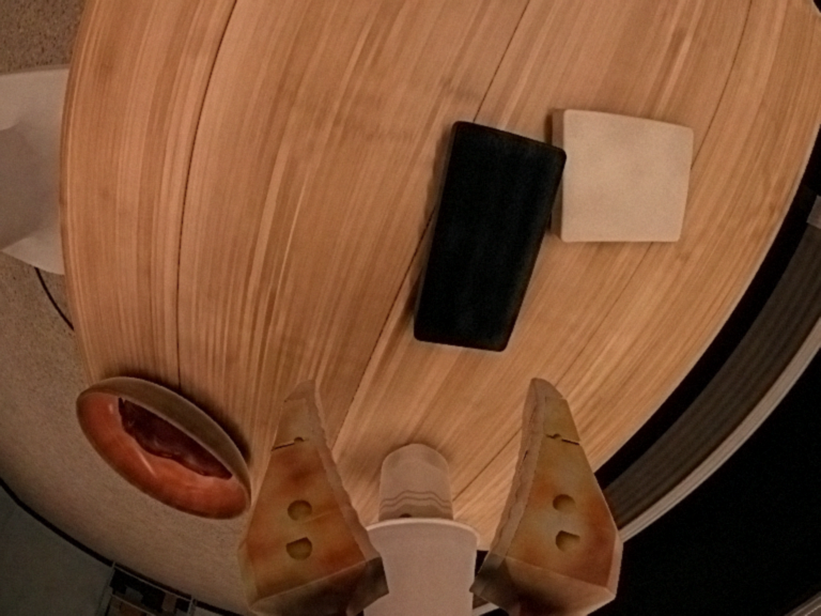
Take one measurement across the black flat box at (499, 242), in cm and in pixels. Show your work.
Real span ≈ 6.1 cm
Edge pixels: (430, 228), (538, 251)
Apparent span = √((538 − 430)² + (251 − 228)²) = 110 px
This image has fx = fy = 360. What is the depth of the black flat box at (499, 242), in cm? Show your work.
Depth = focal length × real span / apparent span = 360 × 6.1 / 110 = 20.0 cm
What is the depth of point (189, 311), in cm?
24.0
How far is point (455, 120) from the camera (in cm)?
17.8
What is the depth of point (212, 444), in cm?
24.7
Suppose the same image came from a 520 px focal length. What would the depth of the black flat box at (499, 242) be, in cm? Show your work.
Depth = focal length × real span / apparent span = 520 × 6.1 / 110 = 28.8 cm
